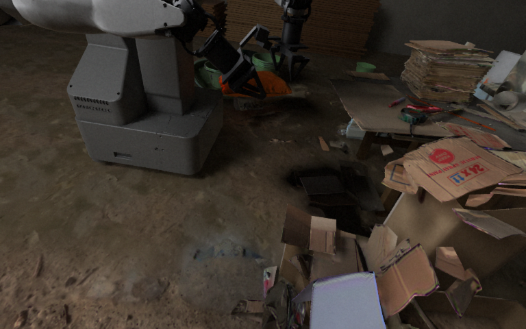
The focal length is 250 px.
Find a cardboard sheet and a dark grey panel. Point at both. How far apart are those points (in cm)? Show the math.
Cardboard sheet: pixel (374, 103), depth ≈ 93.0 cm
Dark grey panel: pixel (334, 186), depth ≈ 119.0 cm
Gap across the image ≈ 33.4 cm
Depth gap = 119.0 - 93.0 = 26.0 cm
Distance = √(gap across the image² + depth gap²) = √(33.4² + 26.0²) = 42.3 cm
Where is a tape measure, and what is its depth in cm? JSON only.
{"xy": [414, 116], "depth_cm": 80.4}
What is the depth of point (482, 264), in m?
0.722
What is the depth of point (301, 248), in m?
0.815
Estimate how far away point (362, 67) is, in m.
2.437
